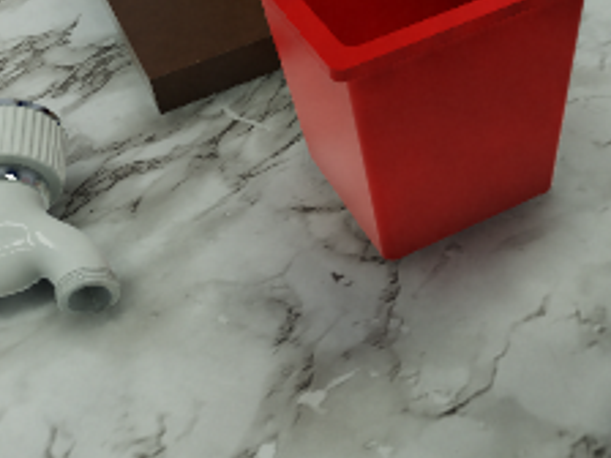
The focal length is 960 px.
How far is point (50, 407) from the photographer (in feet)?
0.980

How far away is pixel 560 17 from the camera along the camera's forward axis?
0.885 feet

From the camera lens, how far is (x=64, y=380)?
0.305 meters

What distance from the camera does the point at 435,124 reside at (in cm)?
27.8

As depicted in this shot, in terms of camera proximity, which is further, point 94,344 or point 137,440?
point 94,344

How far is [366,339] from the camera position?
0.298 metres

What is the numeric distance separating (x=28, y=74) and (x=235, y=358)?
7.51 inches

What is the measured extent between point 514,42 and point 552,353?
9.2cm

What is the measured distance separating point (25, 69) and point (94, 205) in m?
0.103

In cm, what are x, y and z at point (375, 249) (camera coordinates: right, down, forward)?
(2.3, 0.7, 32.2)

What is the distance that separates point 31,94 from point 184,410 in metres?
0.184

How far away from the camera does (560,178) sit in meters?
0.332

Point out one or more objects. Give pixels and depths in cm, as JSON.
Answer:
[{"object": "red bin", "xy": [462, 1], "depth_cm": 34.0}]

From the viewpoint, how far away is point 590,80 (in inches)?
14.36

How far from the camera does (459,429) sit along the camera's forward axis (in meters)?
0.272

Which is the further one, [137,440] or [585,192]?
[585,192]

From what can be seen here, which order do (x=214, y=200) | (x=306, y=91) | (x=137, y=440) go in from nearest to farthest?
(x=137, y=440)
(x=306, y=91)
(x=214, y=200)

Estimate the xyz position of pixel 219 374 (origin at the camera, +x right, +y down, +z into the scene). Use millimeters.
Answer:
(-26, 44, 297)
